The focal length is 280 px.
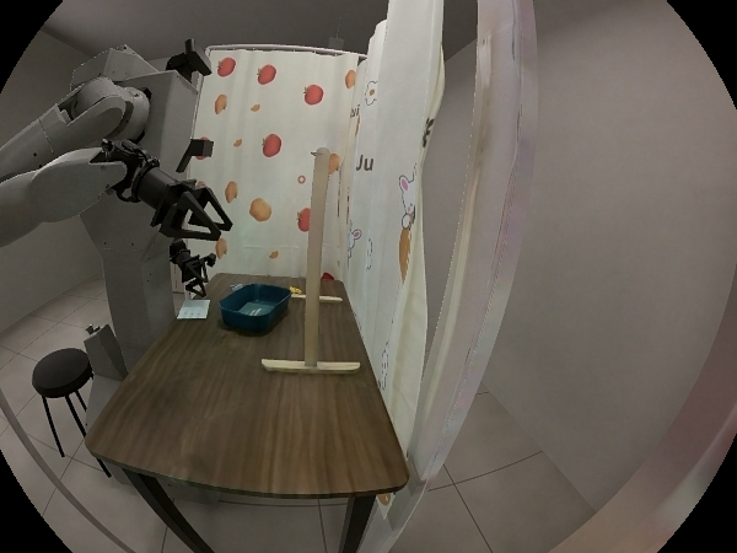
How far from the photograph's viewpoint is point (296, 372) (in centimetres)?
57.8

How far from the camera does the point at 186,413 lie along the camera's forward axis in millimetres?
385

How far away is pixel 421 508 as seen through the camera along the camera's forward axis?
861mm

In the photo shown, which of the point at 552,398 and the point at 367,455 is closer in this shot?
the point at 367,455

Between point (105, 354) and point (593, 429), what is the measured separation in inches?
79.42

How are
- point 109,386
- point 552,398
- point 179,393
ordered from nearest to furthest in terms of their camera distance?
point 179,393, point 109,386, point 552,398

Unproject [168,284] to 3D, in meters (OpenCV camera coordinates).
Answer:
(-0.634, 0.028, 0.732)

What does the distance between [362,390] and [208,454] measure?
0.333 meters

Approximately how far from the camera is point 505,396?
153.2 centimetres

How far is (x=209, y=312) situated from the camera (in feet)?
2.530

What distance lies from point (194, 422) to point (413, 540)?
0.939m

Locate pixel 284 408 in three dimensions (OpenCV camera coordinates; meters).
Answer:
(-0.155, 0.246, 0.464)

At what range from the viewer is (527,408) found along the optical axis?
1326 millimetres

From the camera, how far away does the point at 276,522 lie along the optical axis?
28.34 inches

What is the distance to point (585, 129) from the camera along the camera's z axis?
97.1 cm

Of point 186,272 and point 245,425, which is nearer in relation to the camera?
point 245,425

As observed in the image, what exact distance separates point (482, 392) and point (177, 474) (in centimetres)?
182.8

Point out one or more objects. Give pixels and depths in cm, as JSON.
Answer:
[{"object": "dark blue plastic tray", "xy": [261, 295], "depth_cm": 90.8}, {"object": "wooden clothesline stand", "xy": [310, 329], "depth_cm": 56.3}]
